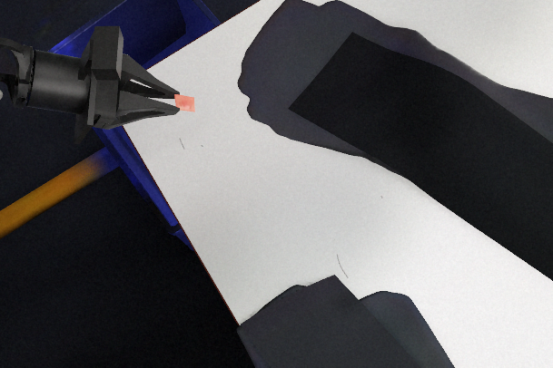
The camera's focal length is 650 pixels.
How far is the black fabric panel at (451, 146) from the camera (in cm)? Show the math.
True size ≈ 11.9 cm
Opposite edges: (423, 190), (485, 94)
Apparent size = √((485 - 423)² + (190 - 94)²) = 114 px
Depth = focal length · true size / apparent size = 650 · 11.9 / 114 = 67.9 cm
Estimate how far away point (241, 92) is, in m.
0.781
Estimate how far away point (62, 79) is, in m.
0.628
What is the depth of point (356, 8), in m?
0.787
